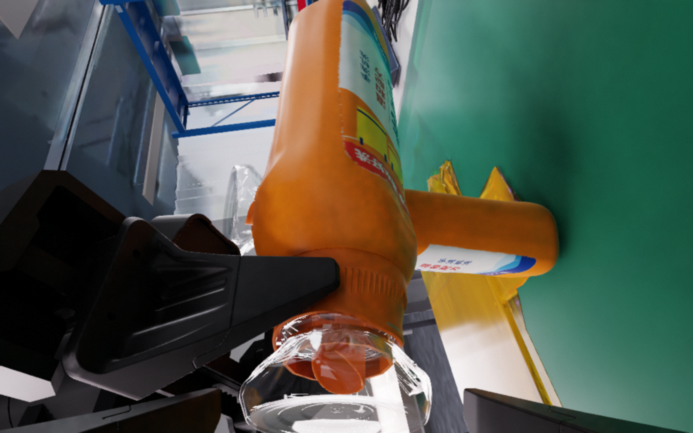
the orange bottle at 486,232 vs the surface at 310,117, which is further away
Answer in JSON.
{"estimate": "orange bottle at 486,232"}

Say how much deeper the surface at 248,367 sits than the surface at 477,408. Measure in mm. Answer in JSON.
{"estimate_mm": 76}

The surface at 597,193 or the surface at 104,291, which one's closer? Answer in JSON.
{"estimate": "surface at 104,291"}

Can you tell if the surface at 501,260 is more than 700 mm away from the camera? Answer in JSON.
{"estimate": false}

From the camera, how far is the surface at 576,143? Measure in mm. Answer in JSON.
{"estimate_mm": 303}

